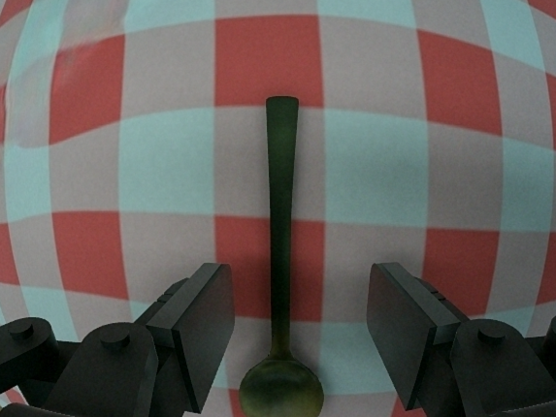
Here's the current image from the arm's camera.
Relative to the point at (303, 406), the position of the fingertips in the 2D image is higher.
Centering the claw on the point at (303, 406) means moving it 0.002m right and 0.064m down.
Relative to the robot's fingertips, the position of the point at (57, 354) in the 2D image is lower.
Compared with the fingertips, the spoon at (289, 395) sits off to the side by 0.004m left.
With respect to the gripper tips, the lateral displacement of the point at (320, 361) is 0.009m right.
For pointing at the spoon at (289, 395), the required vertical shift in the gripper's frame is down.
